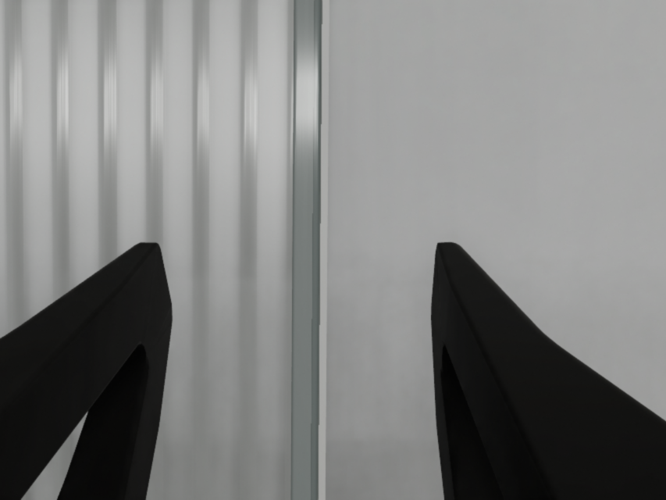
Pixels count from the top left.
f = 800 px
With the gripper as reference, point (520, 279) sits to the right.
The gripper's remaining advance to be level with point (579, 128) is 63 mm.
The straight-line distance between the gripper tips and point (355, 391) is 66 mm.
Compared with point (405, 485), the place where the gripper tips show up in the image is higher.
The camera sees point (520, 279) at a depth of 174 mm.
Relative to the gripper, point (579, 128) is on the right.
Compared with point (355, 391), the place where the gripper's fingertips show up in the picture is higher.
